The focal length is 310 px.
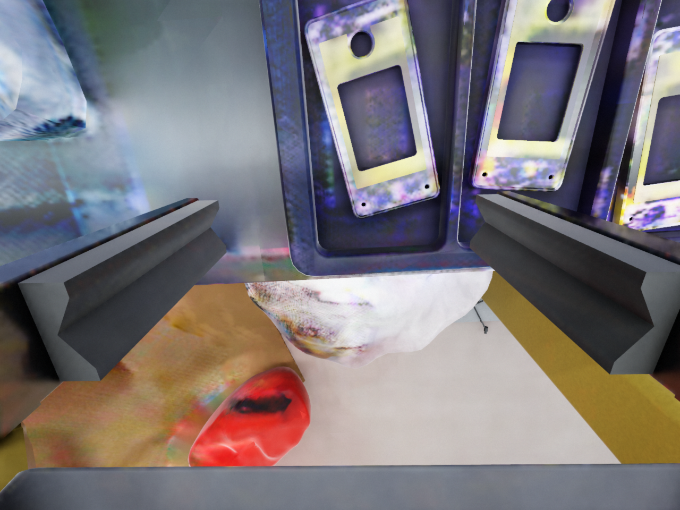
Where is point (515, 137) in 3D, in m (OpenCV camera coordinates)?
(0.099, -0.066, 0.177)

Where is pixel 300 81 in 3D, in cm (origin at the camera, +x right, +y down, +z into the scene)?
(-2.0, -8.7, 15.8)

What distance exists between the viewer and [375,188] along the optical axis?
182 millimetres

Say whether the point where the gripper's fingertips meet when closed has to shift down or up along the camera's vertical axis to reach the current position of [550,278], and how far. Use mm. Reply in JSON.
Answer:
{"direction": "down", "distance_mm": 24}

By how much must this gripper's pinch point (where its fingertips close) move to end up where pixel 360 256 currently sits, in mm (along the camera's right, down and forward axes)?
(10, 19, 57)

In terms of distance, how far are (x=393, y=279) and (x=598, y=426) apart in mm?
444

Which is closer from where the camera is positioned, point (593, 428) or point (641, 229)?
point (641, 229)

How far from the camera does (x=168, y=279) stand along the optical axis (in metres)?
0.084

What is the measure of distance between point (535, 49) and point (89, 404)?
5.862ft

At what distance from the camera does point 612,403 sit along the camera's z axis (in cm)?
49.6

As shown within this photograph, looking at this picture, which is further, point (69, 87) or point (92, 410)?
point (92, 410)

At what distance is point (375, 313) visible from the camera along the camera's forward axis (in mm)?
459

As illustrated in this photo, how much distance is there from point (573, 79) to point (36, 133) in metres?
0.358

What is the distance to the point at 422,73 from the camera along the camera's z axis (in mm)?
166

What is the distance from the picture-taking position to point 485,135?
17.2cm

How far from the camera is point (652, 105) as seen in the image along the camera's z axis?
0.543 ft

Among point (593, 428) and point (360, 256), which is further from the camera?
point (593, 428)

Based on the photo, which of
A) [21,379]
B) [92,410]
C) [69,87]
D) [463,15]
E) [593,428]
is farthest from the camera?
[92,410]

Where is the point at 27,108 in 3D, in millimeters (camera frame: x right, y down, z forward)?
(-211, -99, 212)

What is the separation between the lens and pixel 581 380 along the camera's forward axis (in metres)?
0.563

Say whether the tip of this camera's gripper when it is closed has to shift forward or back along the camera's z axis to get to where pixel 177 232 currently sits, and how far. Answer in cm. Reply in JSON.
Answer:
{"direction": "back", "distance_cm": 4.8}

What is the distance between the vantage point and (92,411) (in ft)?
4.373

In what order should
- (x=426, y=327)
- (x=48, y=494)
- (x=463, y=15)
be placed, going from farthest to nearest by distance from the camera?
(x=426, y=327), (x=463, y=15), (x=48, y=494)

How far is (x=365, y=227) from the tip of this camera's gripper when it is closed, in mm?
65

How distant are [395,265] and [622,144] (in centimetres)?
13.5

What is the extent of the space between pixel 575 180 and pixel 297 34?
17.5cm

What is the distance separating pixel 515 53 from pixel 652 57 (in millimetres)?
67
